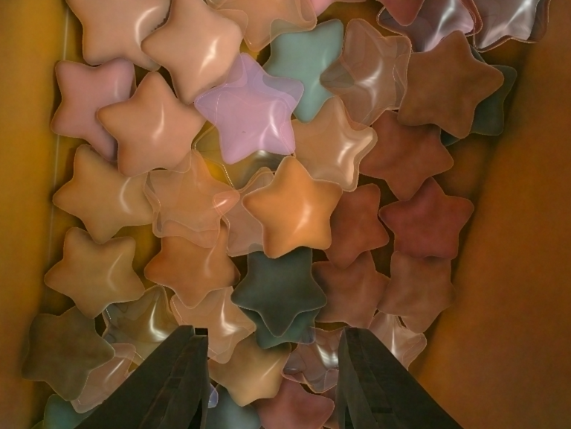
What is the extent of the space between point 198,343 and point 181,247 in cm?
2.8

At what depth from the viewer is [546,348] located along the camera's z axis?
8.9 centimetres

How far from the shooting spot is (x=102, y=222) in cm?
10.5

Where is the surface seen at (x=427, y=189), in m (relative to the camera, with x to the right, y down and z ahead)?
(0.032, -0.006, 0.112)

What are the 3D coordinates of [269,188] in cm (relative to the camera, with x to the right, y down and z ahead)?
(-0.3, -0.5, 10.3)

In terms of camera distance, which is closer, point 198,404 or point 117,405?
point 117,405

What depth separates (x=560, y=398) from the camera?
0.084 meters

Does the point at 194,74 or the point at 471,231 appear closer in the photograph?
the point at 194,74

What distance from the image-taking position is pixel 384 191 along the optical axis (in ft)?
0.381

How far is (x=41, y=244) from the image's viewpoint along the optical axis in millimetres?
110

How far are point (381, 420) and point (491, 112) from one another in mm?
71

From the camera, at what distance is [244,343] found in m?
0.120

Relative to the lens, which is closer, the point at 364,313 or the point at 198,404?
the point at 198,404

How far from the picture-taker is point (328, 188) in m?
0.105

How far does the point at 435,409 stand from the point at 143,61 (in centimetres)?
8.0

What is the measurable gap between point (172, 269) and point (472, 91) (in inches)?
2.85

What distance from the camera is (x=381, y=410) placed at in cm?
6.5
